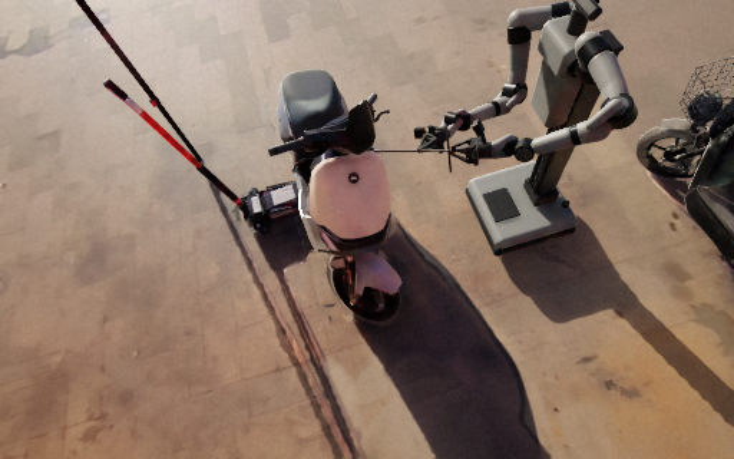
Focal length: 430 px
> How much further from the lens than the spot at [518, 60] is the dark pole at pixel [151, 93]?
0.88 m more distance.
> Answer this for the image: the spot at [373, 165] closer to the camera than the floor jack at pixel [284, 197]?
Yes
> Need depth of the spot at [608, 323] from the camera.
Looks like 2.29 m.
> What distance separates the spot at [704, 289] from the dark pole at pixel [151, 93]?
It's about 3.30 m.
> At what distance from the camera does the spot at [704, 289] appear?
Its depth is about 2.31 m.
